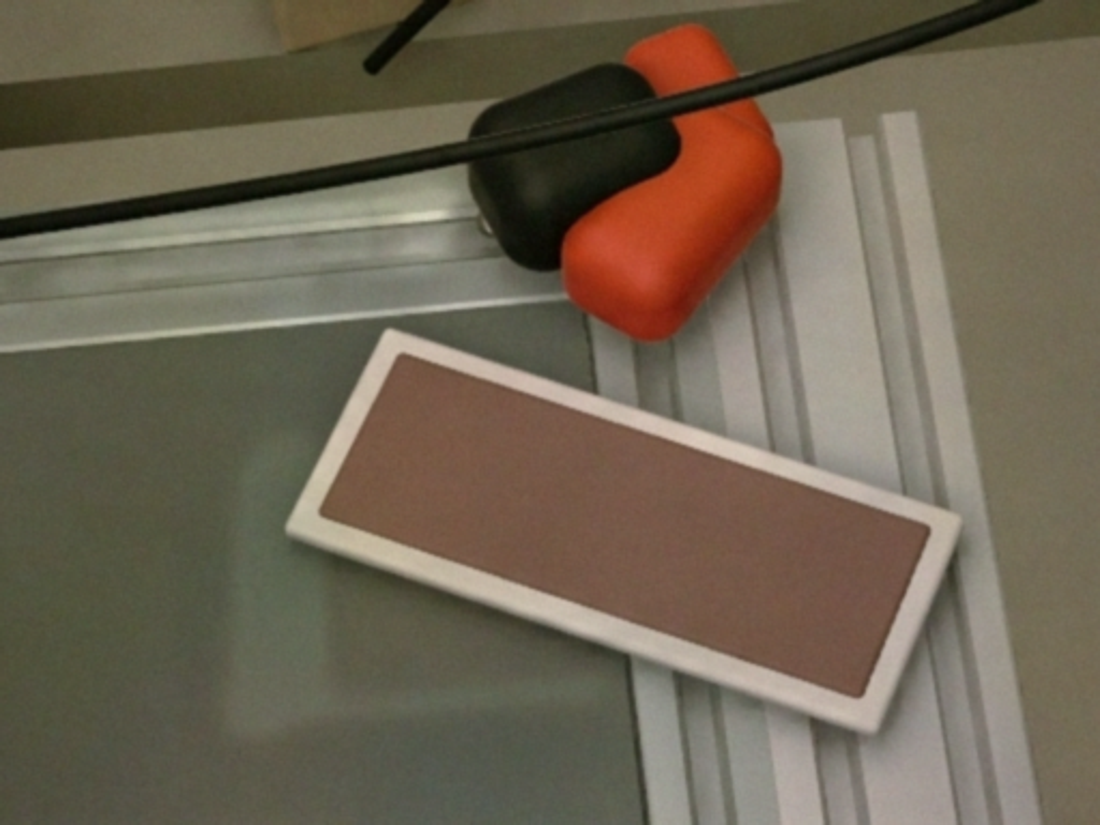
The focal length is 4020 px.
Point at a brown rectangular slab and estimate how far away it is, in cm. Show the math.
Pixel: (813, 561)
Edges: (335, 427), (921, 627)
Span in pixels = √((921 - 335)² + (627 - 427)²) = 619 px
Actual span ≈ 14.9 cm
Depth = focal length × actual span / span in pixels = 4020 × 14.9 / 619 = 96.8 cm
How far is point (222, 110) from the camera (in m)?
1.099
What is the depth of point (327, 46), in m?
1.082
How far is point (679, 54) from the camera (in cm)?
99.8
